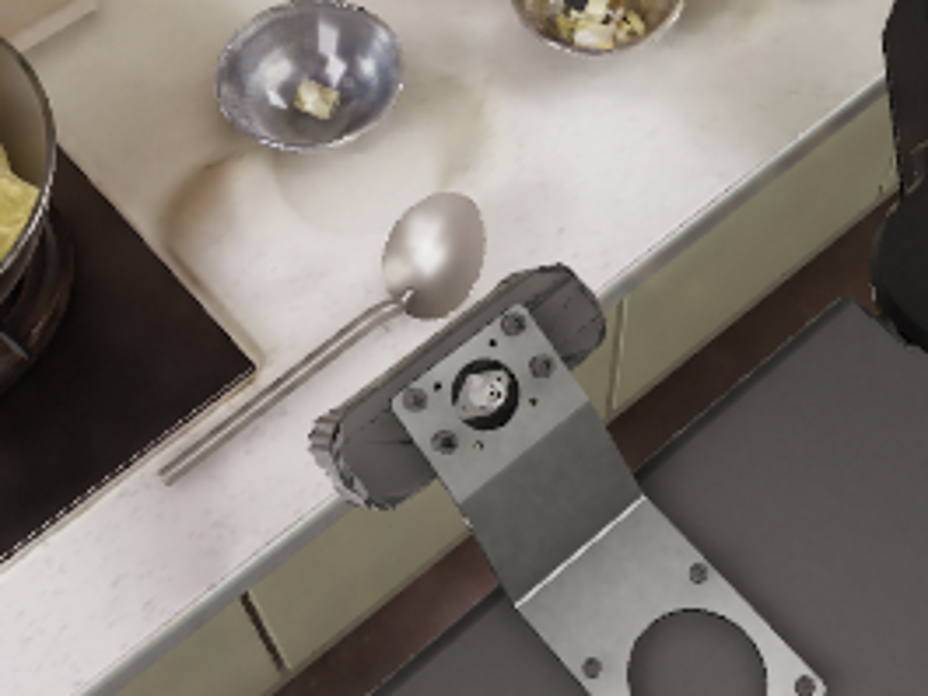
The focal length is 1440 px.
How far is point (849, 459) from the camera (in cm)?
44.9
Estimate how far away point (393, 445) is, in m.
0.412
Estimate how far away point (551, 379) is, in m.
0.426
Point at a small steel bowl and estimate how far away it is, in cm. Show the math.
Position in the image: (330, 29)
Edges: (249, 135), (370, 14)
Size in pixels = sqrt((370 - 249)**2 + (135 - 14)**2) = 171 px
Physical size ~ 14.1 cm
Distance from the camera = focal length * physical size / size in pixels = 1440 * 14.1 / 171 = 118.7 cm
